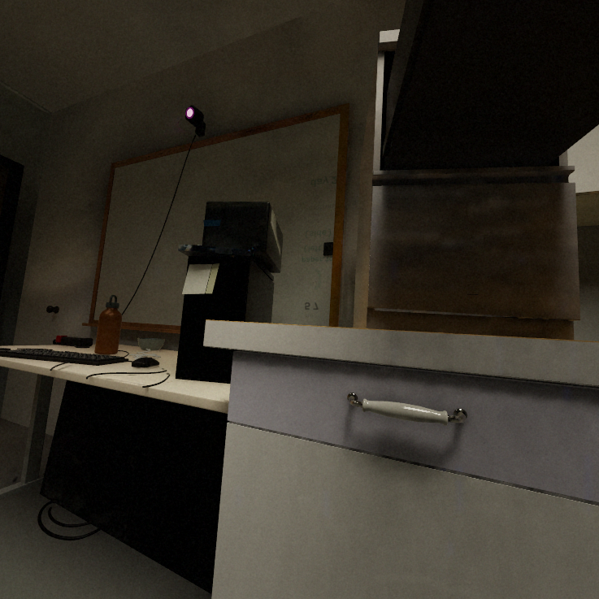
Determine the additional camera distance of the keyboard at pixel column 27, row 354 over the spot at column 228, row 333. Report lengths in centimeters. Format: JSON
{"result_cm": 53.2}
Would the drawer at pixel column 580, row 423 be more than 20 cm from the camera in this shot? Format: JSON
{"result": true}
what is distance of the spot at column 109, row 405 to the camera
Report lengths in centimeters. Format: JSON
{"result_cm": 125.2}
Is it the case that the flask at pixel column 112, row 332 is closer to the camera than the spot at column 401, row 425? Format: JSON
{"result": false}
